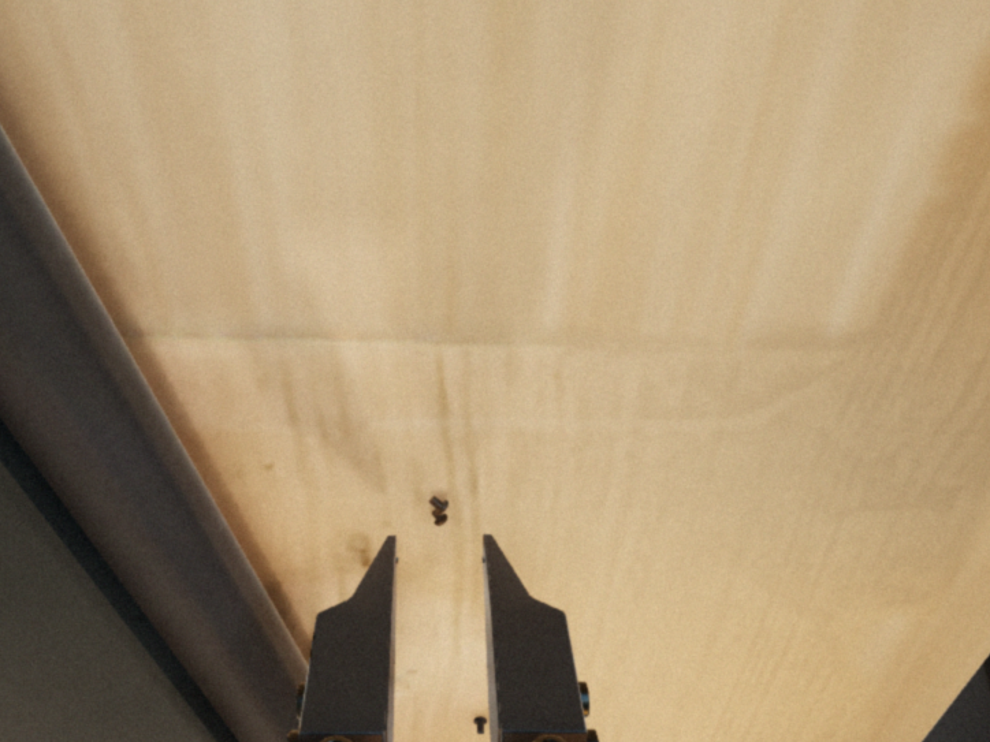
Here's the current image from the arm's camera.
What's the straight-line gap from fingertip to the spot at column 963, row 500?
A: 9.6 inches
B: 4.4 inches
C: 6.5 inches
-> B
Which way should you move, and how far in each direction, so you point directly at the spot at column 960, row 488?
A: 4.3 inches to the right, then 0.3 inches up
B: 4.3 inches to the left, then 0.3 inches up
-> A
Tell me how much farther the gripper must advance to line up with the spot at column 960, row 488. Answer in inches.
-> 0.3 inches.
